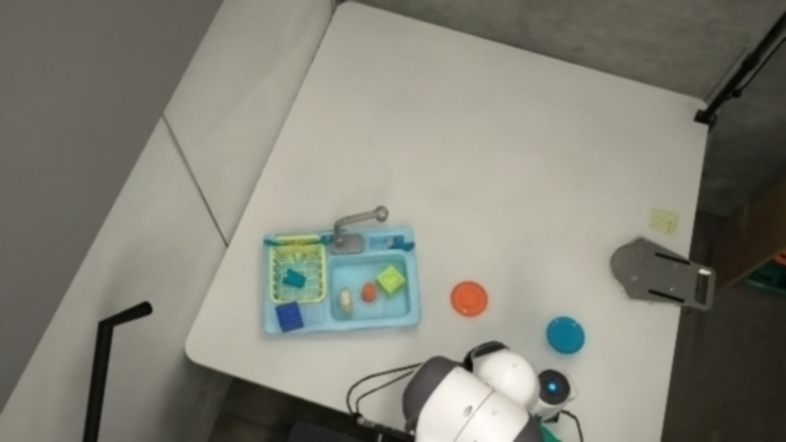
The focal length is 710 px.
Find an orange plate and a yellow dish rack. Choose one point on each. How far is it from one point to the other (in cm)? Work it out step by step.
Orange plate: pixel (473, 305), depth ≈ 186.7 cm
Yellow dish rack: pixel (321, 260), depth ≈ 180.5 cm
Gap in the image plane ≈ 41.2 cm
Depth gap = 186.7 - 180.5 = 6.2 cm
Total distance = √(gap in the image plane² + depth gap²) = √(41.2² + 6.2²) = 41.7 cm
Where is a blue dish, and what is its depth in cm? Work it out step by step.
Position in the image: (560, 339)
Edge pixels: (546, 335), (584, 335)
Size in pixels = 584 - 546 = 38 px
Actual size ≈ 9.6 cm
Depth = focal length · actual size / size in pixels = 710 · 9.6 / 38 = 179.4 cm
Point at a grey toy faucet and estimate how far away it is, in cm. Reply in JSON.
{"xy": [353, 241], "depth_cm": 181.9}
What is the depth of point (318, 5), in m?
2.068
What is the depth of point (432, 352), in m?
1.821
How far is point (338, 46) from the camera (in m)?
2.200
